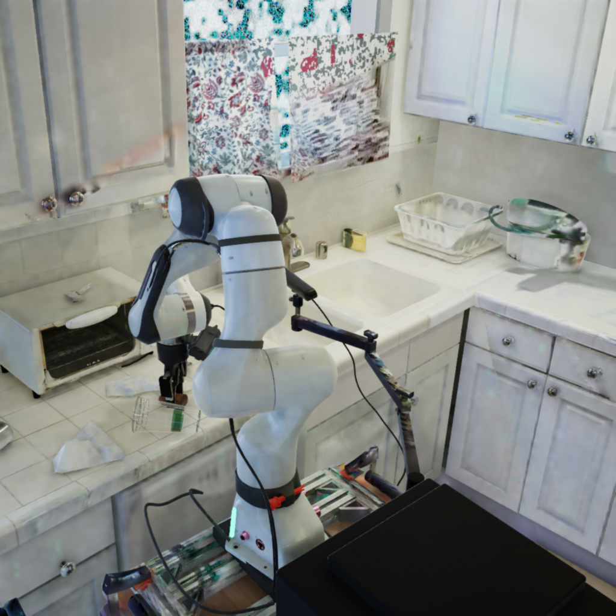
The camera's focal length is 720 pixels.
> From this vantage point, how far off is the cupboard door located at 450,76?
2.69 m
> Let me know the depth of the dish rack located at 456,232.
2.73 m
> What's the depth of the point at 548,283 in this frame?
2.62 m
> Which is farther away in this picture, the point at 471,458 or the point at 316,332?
the point at 471,458
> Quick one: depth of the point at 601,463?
2.39 m
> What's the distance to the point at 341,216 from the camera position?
2.85 m
